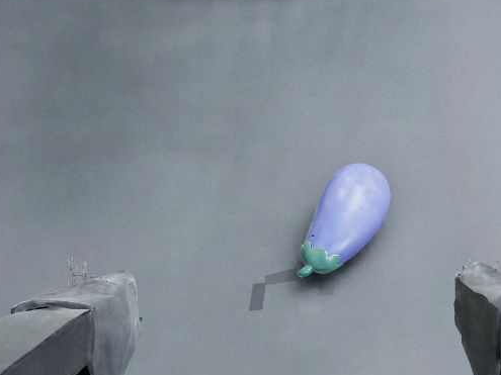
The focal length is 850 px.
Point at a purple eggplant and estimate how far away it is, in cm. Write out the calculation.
Location: (356, 202)
Edge pixels: (326, 272), (369, 165)
Size in the image = √((369 − 326)² + (272 − 165)²) = 115 px
Physical size ≈ 6.8 cm
Distance = focal length × physical size ÷ size in the image = 850 × 6.8 ÷ 115 = 50.3 cm
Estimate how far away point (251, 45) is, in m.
0.627
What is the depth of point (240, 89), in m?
0.597
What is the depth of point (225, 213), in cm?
52.4
